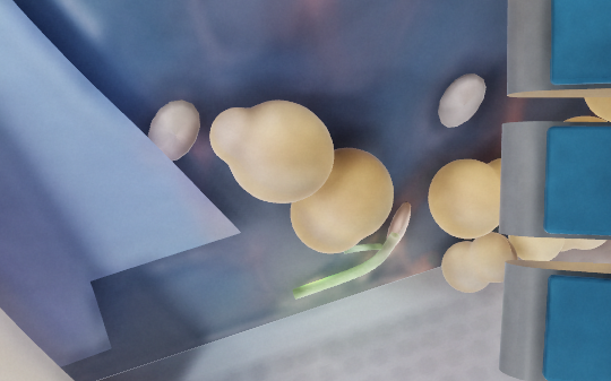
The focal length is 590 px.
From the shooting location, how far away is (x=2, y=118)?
0.153m

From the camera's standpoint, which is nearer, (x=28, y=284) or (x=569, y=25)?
(x=569, y=25)

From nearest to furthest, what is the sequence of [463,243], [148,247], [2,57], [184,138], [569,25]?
[569,25] → [2,57] → [184,138] → [148,247] → [463,243]

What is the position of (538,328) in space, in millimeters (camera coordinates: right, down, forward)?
(49, 29, 125)

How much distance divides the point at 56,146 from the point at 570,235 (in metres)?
0.131

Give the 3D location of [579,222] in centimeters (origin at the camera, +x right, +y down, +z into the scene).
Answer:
(5.5, 0.6, 11.9)

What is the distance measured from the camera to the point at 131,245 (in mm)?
195

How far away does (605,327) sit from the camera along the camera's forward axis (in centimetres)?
12.0

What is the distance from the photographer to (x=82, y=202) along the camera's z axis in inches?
7.00

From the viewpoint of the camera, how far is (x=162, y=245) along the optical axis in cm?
19.8

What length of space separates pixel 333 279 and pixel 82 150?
117 millimetres

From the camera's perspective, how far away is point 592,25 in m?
0.120

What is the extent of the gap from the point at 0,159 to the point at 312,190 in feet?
0.282

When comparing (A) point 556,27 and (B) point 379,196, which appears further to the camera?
(B) point 379,196

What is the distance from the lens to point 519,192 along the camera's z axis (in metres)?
0.125

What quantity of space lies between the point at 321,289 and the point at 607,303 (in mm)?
136

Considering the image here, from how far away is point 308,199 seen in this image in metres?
0.180
